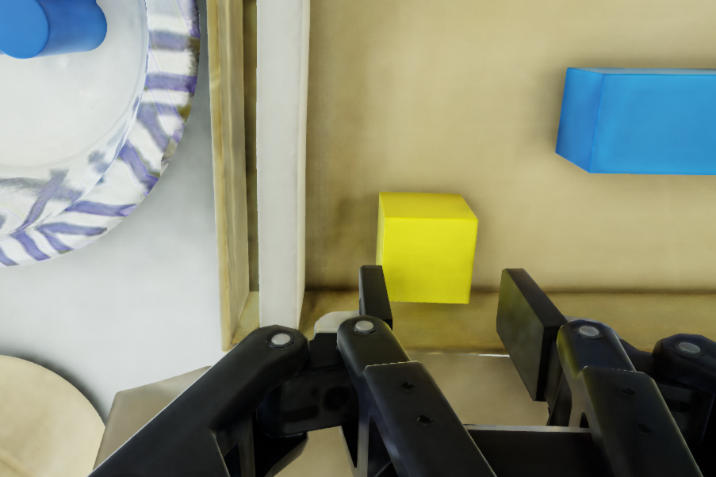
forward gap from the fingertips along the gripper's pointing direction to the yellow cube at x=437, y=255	0.9 cm
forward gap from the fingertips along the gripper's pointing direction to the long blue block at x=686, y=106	0.8 cm
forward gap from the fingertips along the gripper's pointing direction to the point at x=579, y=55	3.7 cm
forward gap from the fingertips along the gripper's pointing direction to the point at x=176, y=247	4.2 cm
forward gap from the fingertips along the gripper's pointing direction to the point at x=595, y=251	3.7 cm
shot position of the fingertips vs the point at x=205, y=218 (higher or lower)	lower
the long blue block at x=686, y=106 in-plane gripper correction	6.8 cm right; 5.6 cm up
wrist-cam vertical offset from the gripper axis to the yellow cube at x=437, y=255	0.9 cm up
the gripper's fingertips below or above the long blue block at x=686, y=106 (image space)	below
